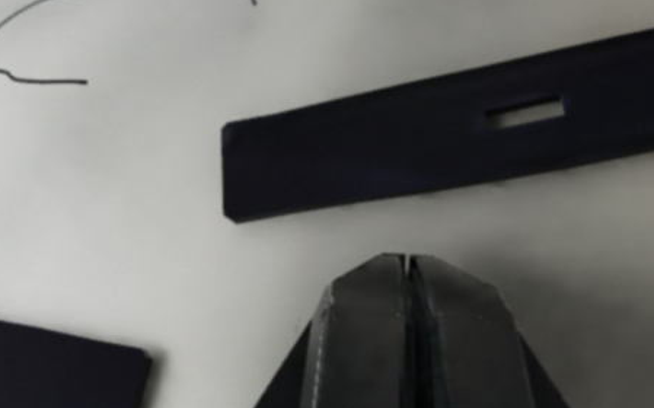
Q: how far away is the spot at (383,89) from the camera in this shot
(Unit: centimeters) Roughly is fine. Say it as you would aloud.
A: Thirteen centimetres.
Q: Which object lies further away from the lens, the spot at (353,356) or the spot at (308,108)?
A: The spot at (308,108).
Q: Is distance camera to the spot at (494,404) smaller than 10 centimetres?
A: Yes.
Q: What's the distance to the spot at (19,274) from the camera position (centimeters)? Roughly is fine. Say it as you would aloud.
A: Fourteen centimetres.
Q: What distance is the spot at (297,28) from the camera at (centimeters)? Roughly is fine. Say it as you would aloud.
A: Fourteen centimetres.
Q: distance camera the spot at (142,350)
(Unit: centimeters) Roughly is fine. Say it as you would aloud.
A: Twelve centimetres.
